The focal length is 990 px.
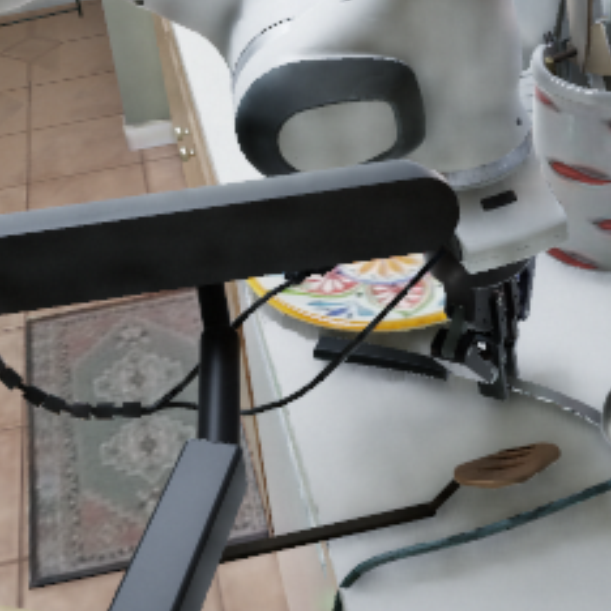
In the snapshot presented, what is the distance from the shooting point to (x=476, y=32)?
1.842 feet

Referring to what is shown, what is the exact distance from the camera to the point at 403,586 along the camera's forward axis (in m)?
0.657

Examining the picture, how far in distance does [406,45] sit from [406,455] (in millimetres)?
314

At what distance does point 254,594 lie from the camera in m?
1.803

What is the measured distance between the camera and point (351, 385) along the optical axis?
2.652ft

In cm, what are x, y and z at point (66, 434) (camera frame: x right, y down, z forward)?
(-52.4, 28.3, 214.0)

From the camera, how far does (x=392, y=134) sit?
1.908 ft

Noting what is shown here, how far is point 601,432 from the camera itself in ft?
2.448

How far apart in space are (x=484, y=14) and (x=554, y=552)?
346 millimetres

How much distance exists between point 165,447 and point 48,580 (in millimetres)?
379

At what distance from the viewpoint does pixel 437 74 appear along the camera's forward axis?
573 mm

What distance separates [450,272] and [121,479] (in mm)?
1479

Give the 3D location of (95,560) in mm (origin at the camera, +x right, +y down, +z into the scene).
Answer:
(-401, 484, 1871)

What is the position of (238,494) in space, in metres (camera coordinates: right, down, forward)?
(-0.021, 0.057, 0.302)

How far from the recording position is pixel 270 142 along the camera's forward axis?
1.906ft

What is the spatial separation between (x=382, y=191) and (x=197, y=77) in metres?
1.008

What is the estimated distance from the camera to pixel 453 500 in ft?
2.328
